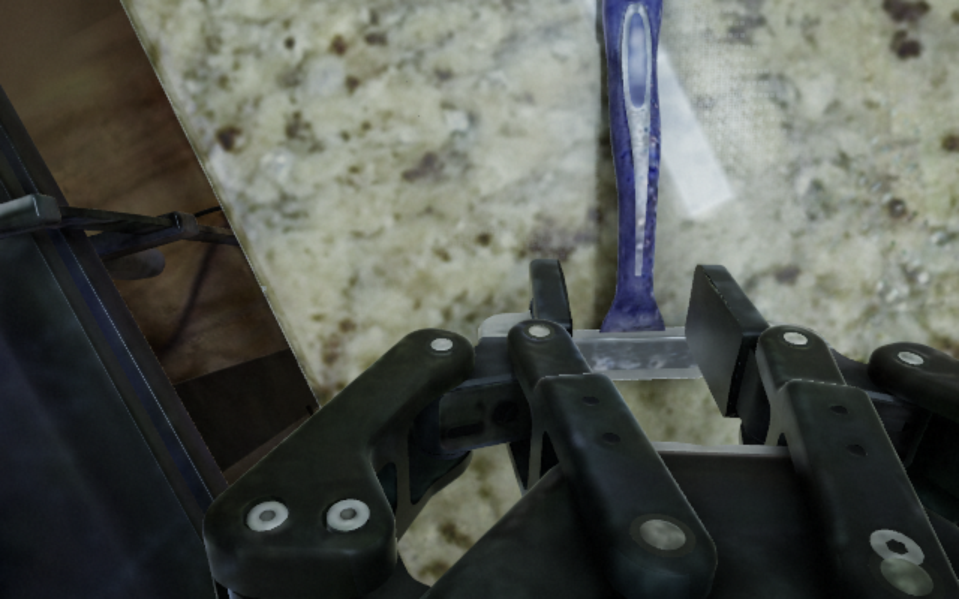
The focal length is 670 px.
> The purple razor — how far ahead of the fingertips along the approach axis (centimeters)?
4.1 centimeters
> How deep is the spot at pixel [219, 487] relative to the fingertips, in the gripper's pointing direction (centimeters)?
9.7 centimeters
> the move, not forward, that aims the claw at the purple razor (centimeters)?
right 0.4 centimeters, up 5.4 centimeters
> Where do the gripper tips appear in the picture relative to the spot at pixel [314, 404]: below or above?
above
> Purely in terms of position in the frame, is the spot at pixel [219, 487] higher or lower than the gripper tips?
lower
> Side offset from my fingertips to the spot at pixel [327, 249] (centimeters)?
left 8.4 centimeters
